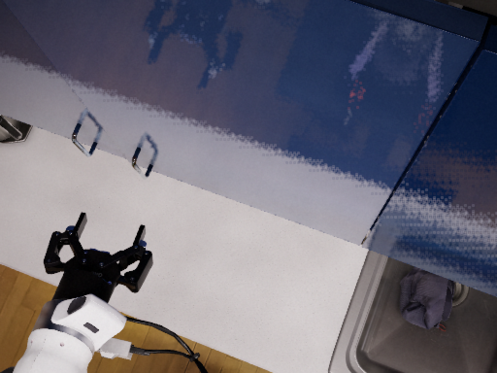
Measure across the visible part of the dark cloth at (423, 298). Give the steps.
Actual size ≈ 13.3 cm
Opposite edges: (400, 291), (452, 307)
Apparent size = sqrt((452 - 400)^2 + (307 - 291)^2) = 54 px
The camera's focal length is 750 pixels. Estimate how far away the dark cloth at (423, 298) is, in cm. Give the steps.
Depth = focal length * actual size / apparent size = 750 * 13.3 / 54 = 184.7 cm
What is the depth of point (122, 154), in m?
1.32
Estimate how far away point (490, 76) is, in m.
0.51
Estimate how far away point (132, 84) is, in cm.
85.8
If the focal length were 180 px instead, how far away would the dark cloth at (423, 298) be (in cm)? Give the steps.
Depth = focal length * actual size / apparent size = 180 * 13.3 / 54 = 44.3 cm
